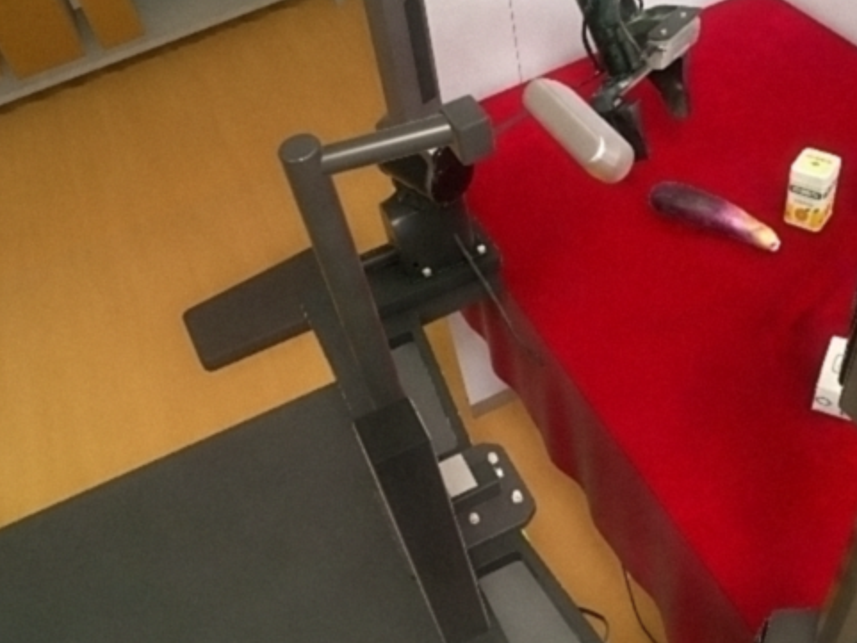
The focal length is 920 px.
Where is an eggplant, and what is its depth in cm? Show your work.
Location: (677, 205)
Opposite edges: (650, 192), (774, 233)
Apparent size = sqrt((774 - 650)^2 + (233 - 192)^2) = 131 px
Actual size: about 14.8 cm
Depth = focal length * actual size / apparent size = 920 * 14.8 / 131 = 103.9 cm
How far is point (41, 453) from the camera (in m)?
2.028
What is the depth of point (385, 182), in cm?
244.7
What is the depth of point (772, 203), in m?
1.096
